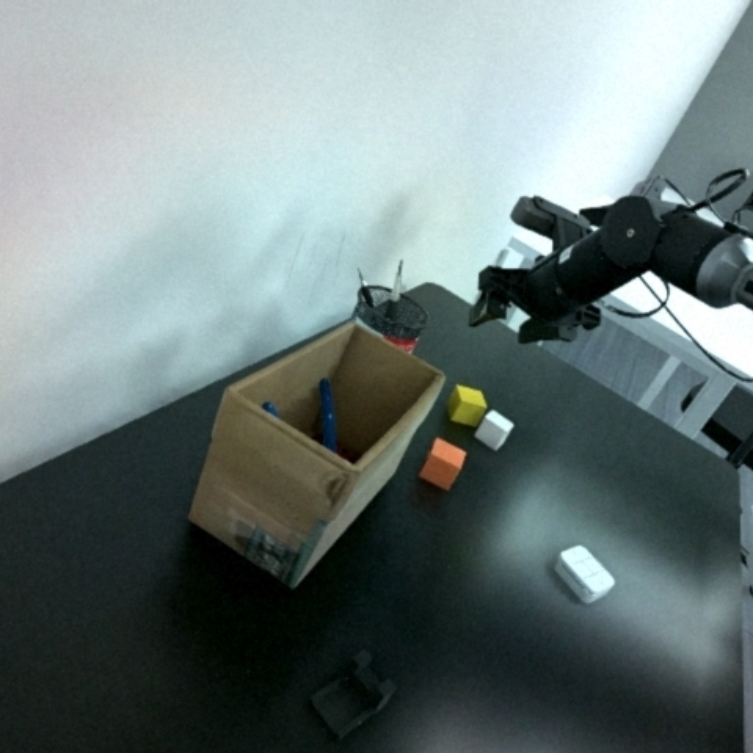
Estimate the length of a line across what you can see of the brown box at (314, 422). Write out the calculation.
Real size ≈ 22.7 cm
Endpoints: (232, 547), (374, 333)
Size in the image = √((374 − 232)² + (547 − 333)²) = 257 px
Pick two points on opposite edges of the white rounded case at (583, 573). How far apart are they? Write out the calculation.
Real size ≈ 5.7 cm
Endpoints: (563, 550), (603, 596)
Size in the image = √((603 − 563)² + (596 − 550)²) = 61 px
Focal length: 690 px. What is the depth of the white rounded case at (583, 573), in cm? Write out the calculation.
Distance from the camera = focal length × real size / size in the image = 690 × 5.7 / 61 = 64.5 cm
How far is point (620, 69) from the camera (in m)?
1.798
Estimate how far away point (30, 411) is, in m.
0.531
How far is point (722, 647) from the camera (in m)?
0.706
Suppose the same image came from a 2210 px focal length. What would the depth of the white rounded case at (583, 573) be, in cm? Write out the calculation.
Distance from the camera = focal length × real size / size in the image = 2210 × 5.7 / 61 = 206.5 cm
